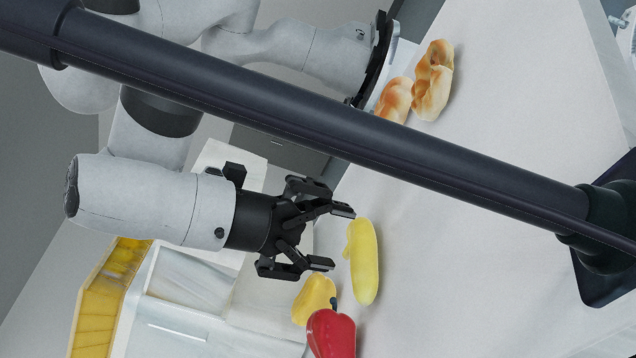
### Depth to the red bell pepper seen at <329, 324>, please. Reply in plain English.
It's about 24.8 inches away.

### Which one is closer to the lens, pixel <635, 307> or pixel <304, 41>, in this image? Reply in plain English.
Looks like pixel <635, 307>.

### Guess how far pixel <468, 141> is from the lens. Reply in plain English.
It's roughly 20.5 inches from the lens.

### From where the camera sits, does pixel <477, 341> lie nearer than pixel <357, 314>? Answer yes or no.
yes

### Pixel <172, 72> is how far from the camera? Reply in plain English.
Pixel <172, 72> sits about 9.1 inches away.

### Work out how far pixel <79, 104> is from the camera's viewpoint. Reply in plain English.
It's 29.4 inches away.

